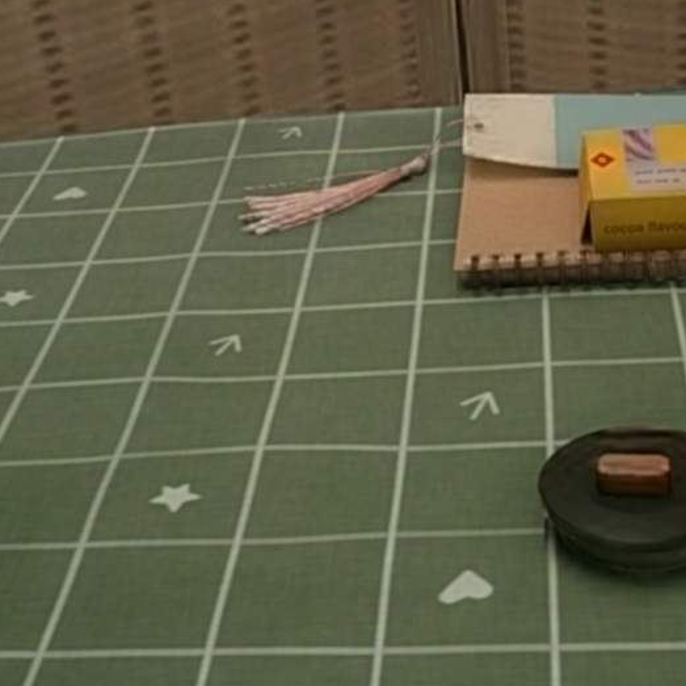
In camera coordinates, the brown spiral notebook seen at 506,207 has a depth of 63.7cm.
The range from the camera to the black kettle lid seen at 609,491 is 45.0cm.
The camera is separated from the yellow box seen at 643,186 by 58.4cm.
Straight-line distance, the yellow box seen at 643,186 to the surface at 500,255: 6.0cm.
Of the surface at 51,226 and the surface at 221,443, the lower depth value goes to the surface at 221,443.
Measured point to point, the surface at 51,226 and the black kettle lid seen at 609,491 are 33.6cm apart.
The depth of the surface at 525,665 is 41.8cm.
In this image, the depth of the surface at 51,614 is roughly 45.9cm.
